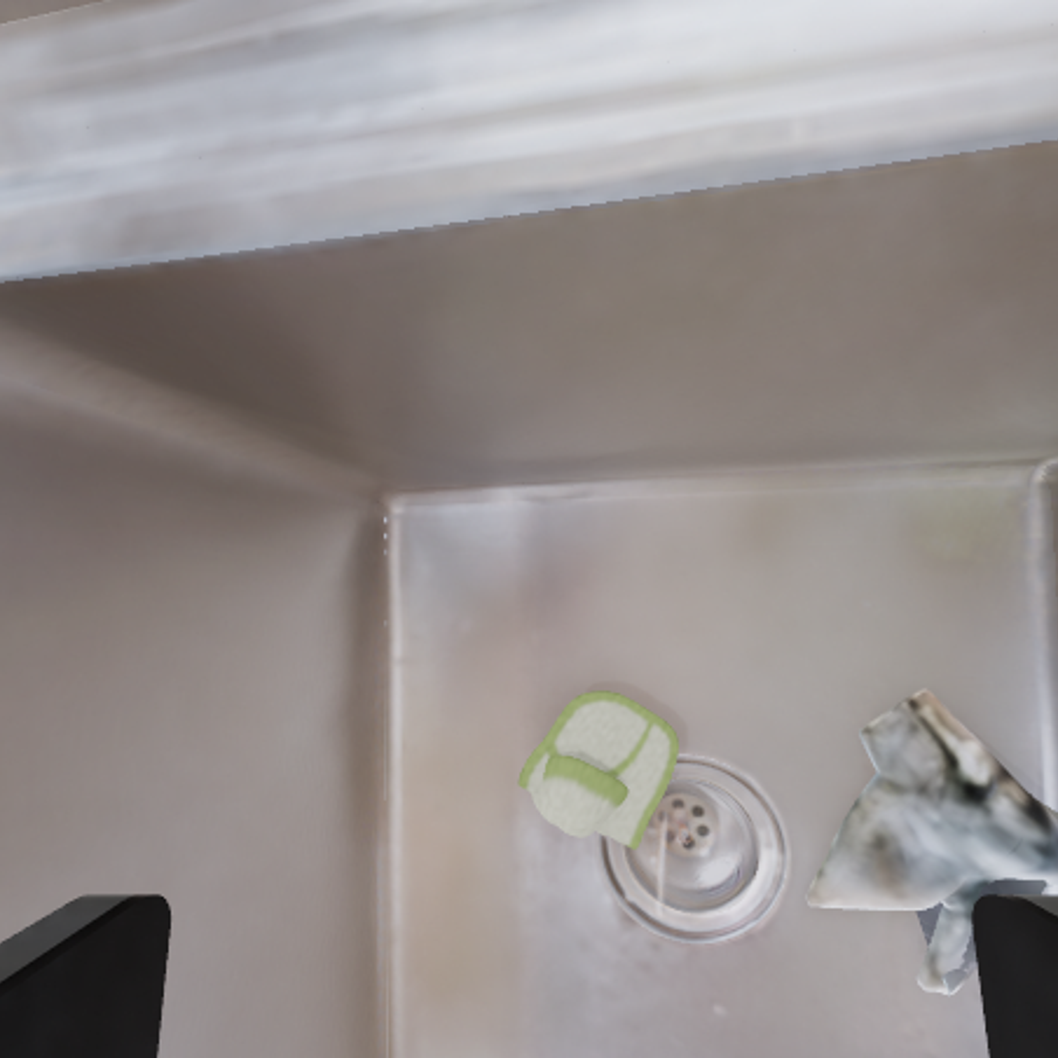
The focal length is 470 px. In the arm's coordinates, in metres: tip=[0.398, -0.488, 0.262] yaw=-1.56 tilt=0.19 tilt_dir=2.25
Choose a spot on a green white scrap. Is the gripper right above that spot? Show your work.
Green white scrap: pixel (612, 778)
Going straight down, the gripper lands at: (590, 643)
Gap right in the picture: about 0.012 m
Gap up in the picture: about -0.076 m
Picture right, in the arm's axes = (cos(yaw), sin(yaw)) = (cos(-1.56), sin(-1.56)) = (0.011, -1.000)
Picture up, in the arm's axes = (-sin(yaw), cos(yaw)) = (1.000, 0.011)
Move = gap right * picture right + gap up * picture up = 0.012 * (0.011, -1.000) + (-0.076) * (1.000, 0.011) = (-0.076, -0.013) m
New position = tip + move = (0.398, -0.488) + (-0.076, -0.013) = (0.322, -0.501) m
Length of the move = sqrt((-0.076)^2 + (-0.013)^2) = 0.077 m
Lined up (within 0.02 m)? 0.077 >= 0.02, so no
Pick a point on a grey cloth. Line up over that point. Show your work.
Grey cloth: pixel (928, 780)
Going straight down, the gripper lands at: (590, 643)
Gap right in the picture: about 0.186 m
Gap up in the picture: about -0.070 m
Picture right, in the arm's axes = (cos(yaw), sin(yaw)) = (cos(-1.56), sin(-1.56)) = (0.011, -1.000)
Picture up, in the arm's axes = (-sin(yaw), cos(yaw)) = (1.000, 0.011)
Move = gap right * picture right + gap up * picture up = 0.186 * (0.011, -1.000) + (-0.070) * (1.000, 0.011) = (-0.068, -0.187) m
New position = tip + move = (0.398, -0.488) + (-0.068, -0.187) = (0.330, -0.675) m
Length of the move = sqrt((-0.068)^2 + (-0.187)^2) = 0.199 m
Already lined up (within 0.02 m)? 0.199 >= 0.02, so no
